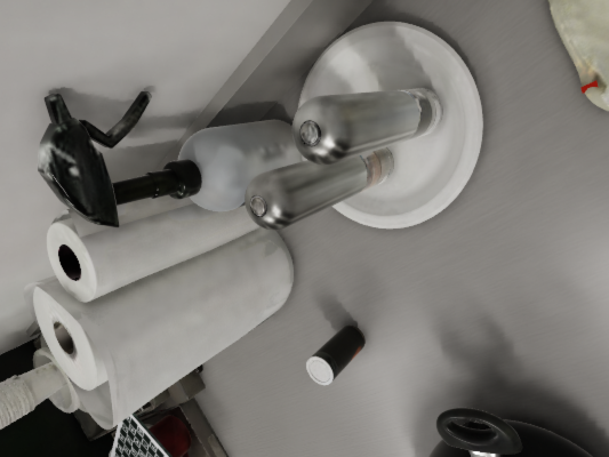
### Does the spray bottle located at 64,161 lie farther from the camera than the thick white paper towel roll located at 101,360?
no

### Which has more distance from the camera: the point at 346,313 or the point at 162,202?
I think the point at 346,313.

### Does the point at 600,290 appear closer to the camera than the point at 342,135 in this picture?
no

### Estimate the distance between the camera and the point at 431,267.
About 20.7 inches from the camera.

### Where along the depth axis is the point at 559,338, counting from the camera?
The depth is 18.2 inches.

